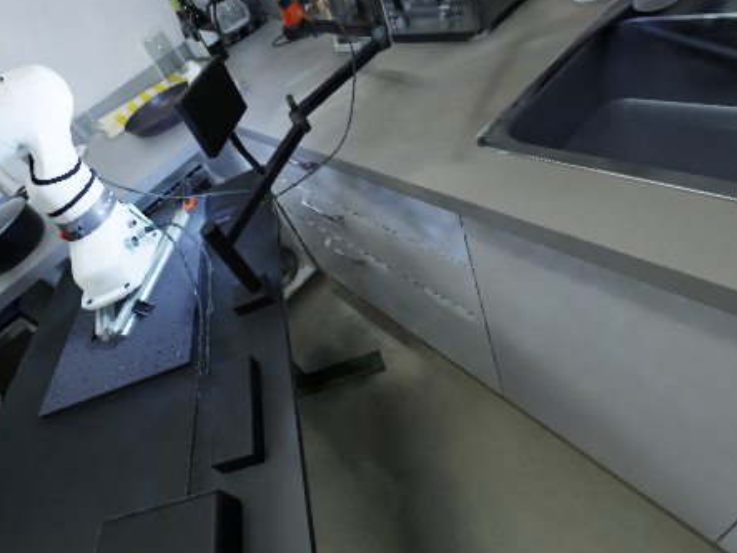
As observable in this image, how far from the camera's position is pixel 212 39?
1376 mm

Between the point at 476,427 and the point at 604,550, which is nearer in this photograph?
the point at 604,550

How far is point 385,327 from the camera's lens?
1637mm

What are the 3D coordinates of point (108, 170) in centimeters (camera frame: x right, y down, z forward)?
(-90.1, -36.5, 115.1)

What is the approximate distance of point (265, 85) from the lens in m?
1.145

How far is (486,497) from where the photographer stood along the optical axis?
1269 mm

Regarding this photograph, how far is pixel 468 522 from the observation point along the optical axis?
124.6 centimetres

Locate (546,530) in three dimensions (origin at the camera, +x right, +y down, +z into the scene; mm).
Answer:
(381, 583, 1208)

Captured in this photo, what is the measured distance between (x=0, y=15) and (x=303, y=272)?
1.552 m

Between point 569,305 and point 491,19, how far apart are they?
2.031ft

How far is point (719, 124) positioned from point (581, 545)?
0.955m

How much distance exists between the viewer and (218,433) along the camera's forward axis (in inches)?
19.51

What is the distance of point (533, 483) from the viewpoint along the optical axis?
4.154ft

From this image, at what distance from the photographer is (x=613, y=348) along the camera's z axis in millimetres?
742

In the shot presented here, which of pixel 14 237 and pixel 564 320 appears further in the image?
pixel 14 237

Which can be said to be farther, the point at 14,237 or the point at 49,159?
the point at 14,237

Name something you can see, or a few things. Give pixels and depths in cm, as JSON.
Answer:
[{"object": "drawer", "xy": [356, 227], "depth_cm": 108.4}]

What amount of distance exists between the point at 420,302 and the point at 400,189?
51.9 centimetres
